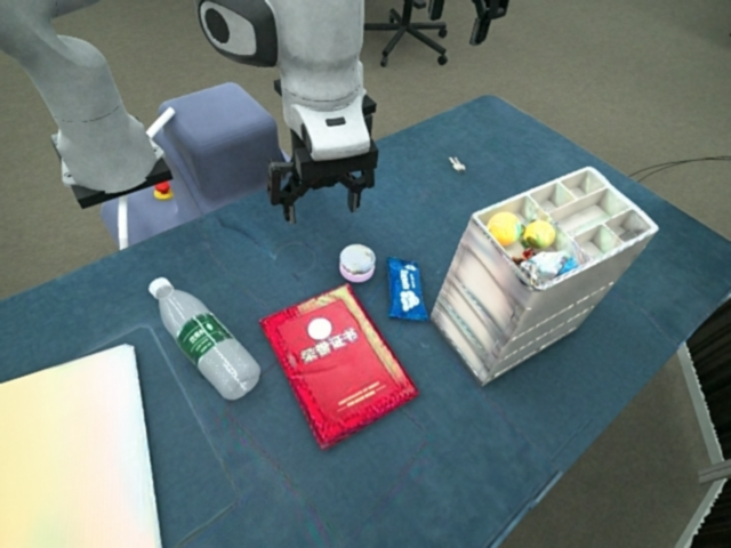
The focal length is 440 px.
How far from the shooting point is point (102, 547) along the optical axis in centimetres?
49.8

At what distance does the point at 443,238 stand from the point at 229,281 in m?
0.399

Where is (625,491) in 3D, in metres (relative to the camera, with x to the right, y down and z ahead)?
(0.744, 0.623, 1.259)

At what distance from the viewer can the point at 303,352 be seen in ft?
2.173

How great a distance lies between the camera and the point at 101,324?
0.674 metres

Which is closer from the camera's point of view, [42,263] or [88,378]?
[88,378]

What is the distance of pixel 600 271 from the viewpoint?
1.738 feet

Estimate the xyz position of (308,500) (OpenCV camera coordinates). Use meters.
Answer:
(-0.070, 0.282, 0.548)

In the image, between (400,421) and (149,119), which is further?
(149,119)

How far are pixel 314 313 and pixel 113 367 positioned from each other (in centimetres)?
29.3

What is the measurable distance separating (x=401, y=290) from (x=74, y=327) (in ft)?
1.667

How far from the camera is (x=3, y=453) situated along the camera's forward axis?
0.542 metres

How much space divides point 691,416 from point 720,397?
0.533 ft

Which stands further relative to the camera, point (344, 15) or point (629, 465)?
point (629, 465)

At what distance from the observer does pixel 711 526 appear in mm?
1080

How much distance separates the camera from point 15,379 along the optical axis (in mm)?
594

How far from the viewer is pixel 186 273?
0.744 meters
